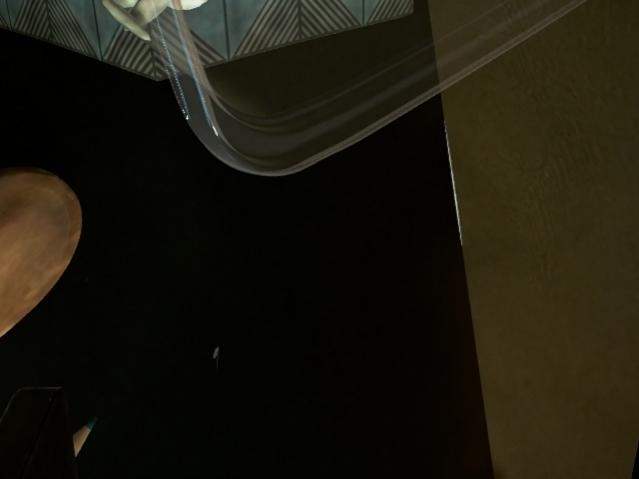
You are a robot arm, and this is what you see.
| farther from viewpoint the point at 73,395 vs the point at 568,134 | point at 568,134 |
| dist the point at 236,375 to the point at 42,160 (centimeters) | 18.5 |
| Euclidean distance the point at 184,343 to the point at 424,398 (centimeters) | 25.1 |
| the point at 424,398 range from camera (centimeters) | 65.7 |
| distance to the point at 236,375 minus distance to the point at 42,160 (centimeters) | 12.9 |
| the point at 184,343 distance from lens (centimeters) | 46.6 |
| direct distance the point at 73,395–the point at 568,134 (centimeters) | 30.1 |
| the point at 374,410 distance to camera (centimeters) | 61.5 |
